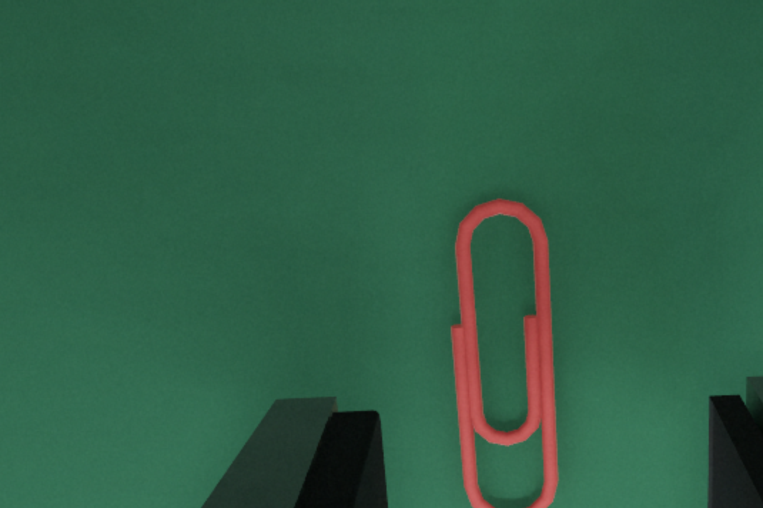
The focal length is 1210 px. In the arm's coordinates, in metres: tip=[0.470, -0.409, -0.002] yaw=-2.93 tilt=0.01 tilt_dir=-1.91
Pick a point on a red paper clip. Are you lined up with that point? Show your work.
Red paper clip: at (541, 340)
Spot straight below the gripper: (537, 402)
Gap right in the image ≈ 0.000 m
Gap up in the image ≈ 0.005 m
Image right, in the arm's axes = (cos(yaw), sin(yaw)) = (cos(-2.93), sin(-2.93)) = (-0.978, -0.210)
Image up, in the arm's axes = (-sin(yaw), cos(yaw)) = (0.210, -0.978)
Move = gap right × image right + gap up × image up = 0.000 × (-0.978, -0.210) + 0.005 × (0.210, -0.978) = (0.001, -0.005) m
Goal = tip + move = (0.470, -0.409) + (0.001, -0.005) = (0.471, -0.414) m
Distance to move = √(0.001² + (-0.005)²) = 0.005 m
Lined up (within 0.02 m)? 0.005 < 0.02, so yes
